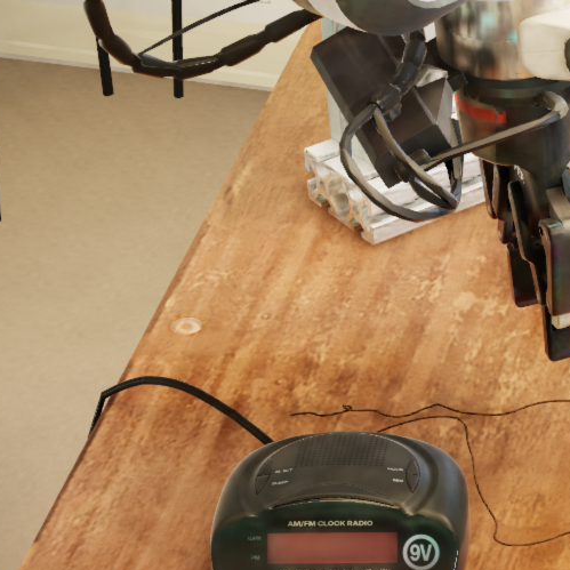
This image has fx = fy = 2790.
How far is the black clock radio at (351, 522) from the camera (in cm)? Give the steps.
Real size: about 13.5 cm
Edges: (212, 522), (470, 522)
Size in pixels = 470 - 212 = 258 px
Distance from the camera = focal length * real size / size in pixels = 2790 * 13.5 / 258 = 146.0 cm
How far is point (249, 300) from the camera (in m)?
1.726
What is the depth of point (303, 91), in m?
1.957
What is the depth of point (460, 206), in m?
1.797
